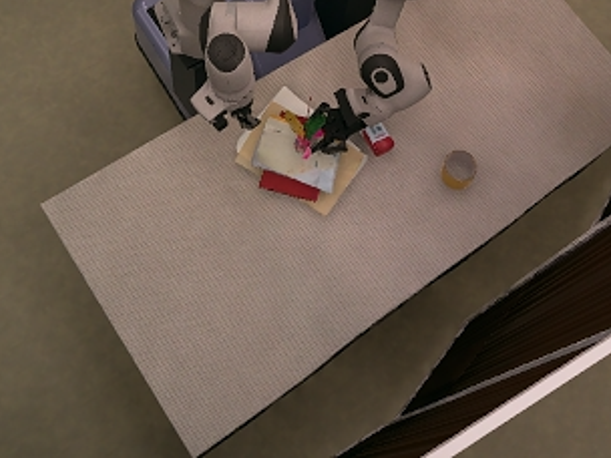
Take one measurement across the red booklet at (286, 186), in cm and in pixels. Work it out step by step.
Actual span ~ 14.2 cm
Endpoints: (261, 178), (317, 197)
Apparent span = sqrt((317 - 261)**2 + (197 - 178)**2) = 59 px
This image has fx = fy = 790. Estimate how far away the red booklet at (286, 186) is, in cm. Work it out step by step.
Depth = focal length * actual span / apparent span = 790 * 14.2 / 59 = 190.1 cm
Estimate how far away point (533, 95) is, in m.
2.12
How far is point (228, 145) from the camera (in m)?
1.96
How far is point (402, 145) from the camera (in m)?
2.02
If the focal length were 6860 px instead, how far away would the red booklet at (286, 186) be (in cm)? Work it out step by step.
Depth = focal length * actual span / apparent span = 6860 * 14.2 / 59 = 1651.1 cm
